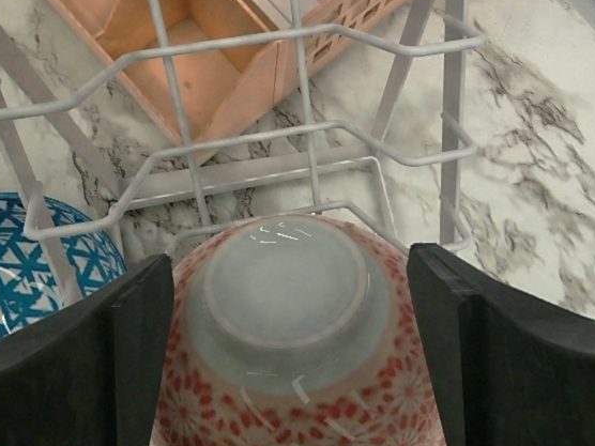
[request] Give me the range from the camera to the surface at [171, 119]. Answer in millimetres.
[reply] about 328 mm
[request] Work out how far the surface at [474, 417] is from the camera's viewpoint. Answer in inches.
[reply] about 4.1 in
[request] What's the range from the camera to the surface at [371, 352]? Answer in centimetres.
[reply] about 15.0 cm
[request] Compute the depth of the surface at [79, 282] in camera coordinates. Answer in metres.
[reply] about 0.302 m
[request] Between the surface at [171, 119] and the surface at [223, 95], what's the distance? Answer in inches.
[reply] about 1.4 in
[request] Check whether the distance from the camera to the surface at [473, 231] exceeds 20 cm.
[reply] yes
